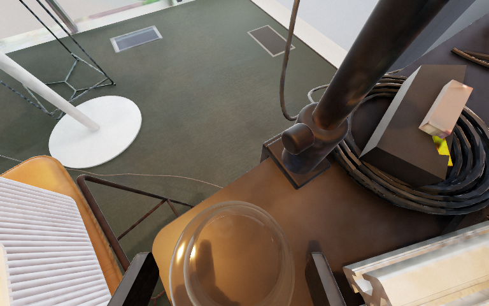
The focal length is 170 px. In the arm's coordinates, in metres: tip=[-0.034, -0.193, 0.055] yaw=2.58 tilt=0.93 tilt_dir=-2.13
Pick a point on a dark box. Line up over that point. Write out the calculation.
Dark box: pixel (440, 88)
Spot straight below the gripper: (236, 239)
Gap right in the image ≈ 0.199 m
Gap up in the image ≈ 0.132 m
Image right, in the arm's axes = (cos(yaw), sin(yaw)) = (cos(2.58), sin(2.58)) = (-0.846, 0.533)
Image up, in the arm's axes = (-sin(yaw), cos(yaw)) = (-0.533, -0.846)
Move = gap right × image right + gap up × image up = 0.199 × (-0.846, 0.533) + 0.132 × (-0.533, -0.846) = (-0.239, -0.006) m
New position = tip + move = (-0.034, -0.193) + (-0.239, -0.006) = (-0.273, -0.199) m
Distance to move = √((-0.239)² + (-0.006)²) = 0.239 m
Lined up before the move (within 0.02 m)? 0.239 ≥ 0.02, so no
